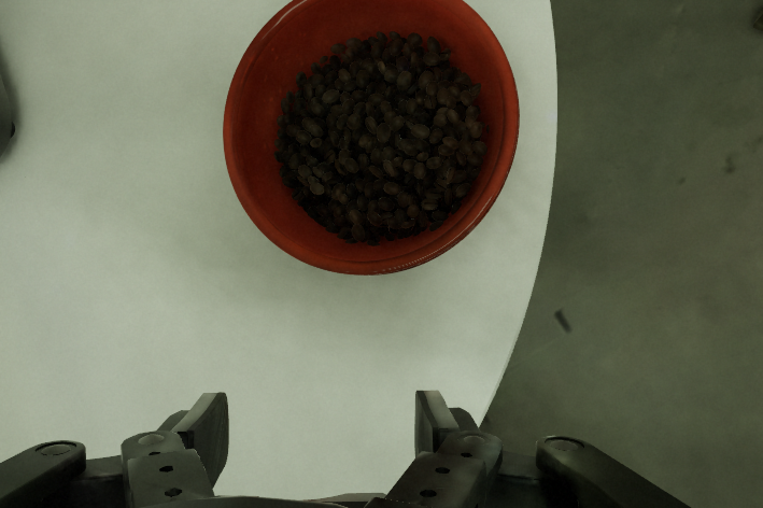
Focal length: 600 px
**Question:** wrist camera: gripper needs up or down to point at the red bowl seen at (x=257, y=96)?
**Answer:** Up.

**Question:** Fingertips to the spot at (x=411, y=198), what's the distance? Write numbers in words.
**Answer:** Nineteen centimetres.

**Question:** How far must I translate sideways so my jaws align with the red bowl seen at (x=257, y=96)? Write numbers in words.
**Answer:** Five centimetres left.

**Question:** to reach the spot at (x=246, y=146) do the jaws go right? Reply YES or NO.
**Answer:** NO.

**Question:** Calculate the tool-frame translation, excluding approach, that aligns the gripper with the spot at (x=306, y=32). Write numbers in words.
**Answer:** Two centimetres left / seventeen centimetres up.

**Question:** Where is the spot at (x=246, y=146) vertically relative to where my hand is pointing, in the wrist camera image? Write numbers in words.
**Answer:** Ten centimetres up.

